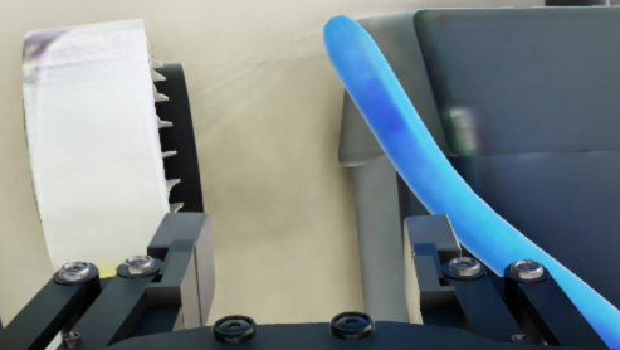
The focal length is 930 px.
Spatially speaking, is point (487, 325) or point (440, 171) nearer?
point (487, 325)

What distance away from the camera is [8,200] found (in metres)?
0.27

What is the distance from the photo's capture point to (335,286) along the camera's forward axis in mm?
283

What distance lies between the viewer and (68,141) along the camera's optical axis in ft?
0.67

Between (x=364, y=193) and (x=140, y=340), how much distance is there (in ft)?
0.49

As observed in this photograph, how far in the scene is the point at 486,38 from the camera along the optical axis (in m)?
0.20

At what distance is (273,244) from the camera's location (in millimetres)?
279

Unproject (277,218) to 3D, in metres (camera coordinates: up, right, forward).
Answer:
(-0.013, -0.010, 0.279)

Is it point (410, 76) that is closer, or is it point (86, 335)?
point (86, 335)

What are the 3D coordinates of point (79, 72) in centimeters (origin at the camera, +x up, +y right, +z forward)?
(2.3, -5.1, 20.9)

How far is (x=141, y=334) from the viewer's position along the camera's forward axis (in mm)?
136

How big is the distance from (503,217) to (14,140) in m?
0.14

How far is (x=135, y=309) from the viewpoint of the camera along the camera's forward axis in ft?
0.46

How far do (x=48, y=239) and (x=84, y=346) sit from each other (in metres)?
0.09

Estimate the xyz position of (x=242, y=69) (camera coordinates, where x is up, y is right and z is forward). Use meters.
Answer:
(0.031, -0.020, 0.275)

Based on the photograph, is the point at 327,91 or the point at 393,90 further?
the point at 327,91

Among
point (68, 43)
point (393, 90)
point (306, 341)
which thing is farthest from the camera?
point (68, 43)

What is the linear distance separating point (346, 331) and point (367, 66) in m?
0.08

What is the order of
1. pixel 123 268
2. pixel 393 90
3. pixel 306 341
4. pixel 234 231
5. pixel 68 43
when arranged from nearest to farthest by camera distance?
pixel 306 341
pixel 123 268
pixel 393 90
pixel 68 43
pixel 234 231

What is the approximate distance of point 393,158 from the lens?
191mm

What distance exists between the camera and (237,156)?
10.87 inches

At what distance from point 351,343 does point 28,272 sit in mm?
172

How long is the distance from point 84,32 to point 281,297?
0.10 meters
